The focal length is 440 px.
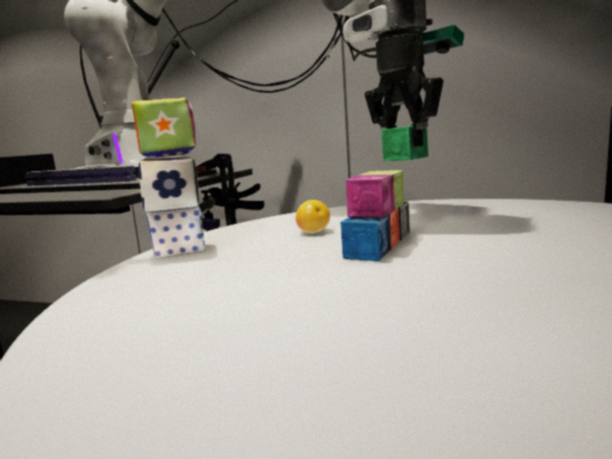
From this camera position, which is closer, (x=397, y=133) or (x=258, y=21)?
(x=397, y=133)

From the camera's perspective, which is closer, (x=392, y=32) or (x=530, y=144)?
(x=392, y=32)

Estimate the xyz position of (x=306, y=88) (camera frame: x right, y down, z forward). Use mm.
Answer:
(2, -620, 1913)

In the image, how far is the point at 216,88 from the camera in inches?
80.74

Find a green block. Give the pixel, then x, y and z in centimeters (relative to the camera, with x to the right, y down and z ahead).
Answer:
(391, 137), at (14.2, -15.3, 72.3)

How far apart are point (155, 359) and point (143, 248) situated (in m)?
2.176

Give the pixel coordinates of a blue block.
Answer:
[366,232]

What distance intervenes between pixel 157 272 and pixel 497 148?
1.519m

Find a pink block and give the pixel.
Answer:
[367, 196]

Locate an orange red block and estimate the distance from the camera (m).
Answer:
[394, 232], 0.650 m

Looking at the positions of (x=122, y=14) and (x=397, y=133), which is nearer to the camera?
(x=397, y=133)

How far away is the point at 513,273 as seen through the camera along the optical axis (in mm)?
506

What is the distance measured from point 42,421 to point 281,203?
1.800 meters

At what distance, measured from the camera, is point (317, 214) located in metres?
0.750

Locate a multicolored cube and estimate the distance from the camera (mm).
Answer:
(165, 133), 642 mm

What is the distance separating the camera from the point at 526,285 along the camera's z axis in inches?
18.35

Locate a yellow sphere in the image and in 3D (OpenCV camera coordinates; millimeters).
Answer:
[307,220], at (2, -16, 748)

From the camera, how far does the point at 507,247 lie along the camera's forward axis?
23.99 inches

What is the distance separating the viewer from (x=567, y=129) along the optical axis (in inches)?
64.14

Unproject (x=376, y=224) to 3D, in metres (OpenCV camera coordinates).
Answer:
(0.093, -0.007, 0.573)

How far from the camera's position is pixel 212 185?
2.174m

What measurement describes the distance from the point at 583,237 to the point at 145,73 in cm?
209.2

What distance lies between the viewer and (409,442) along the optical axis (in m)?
0.248
